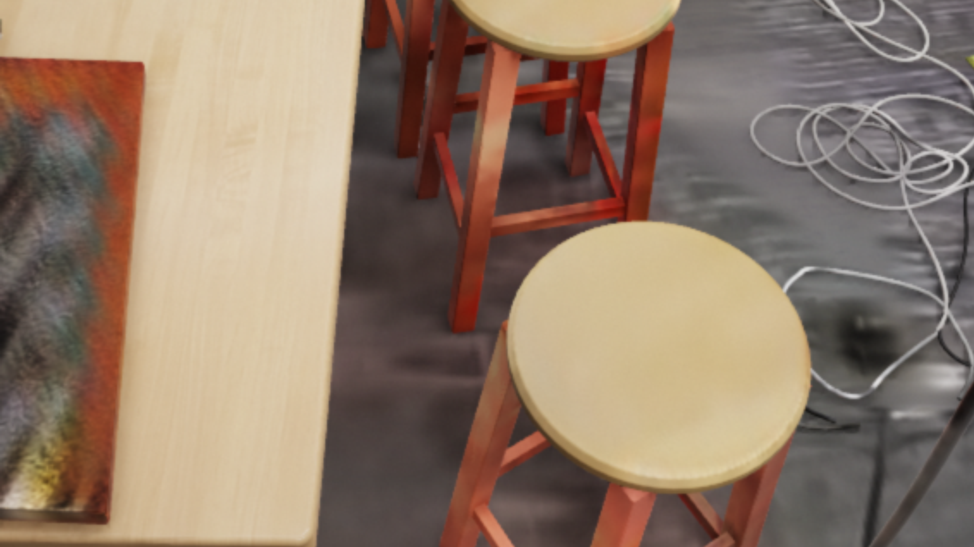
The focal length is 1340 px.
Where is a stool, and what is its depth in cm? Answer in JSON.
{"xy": [635, 372], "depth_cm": 141.3}
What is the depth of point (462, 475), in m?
1.737
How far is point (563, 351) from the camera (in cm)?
142.1
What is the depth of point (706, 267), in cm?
151.2
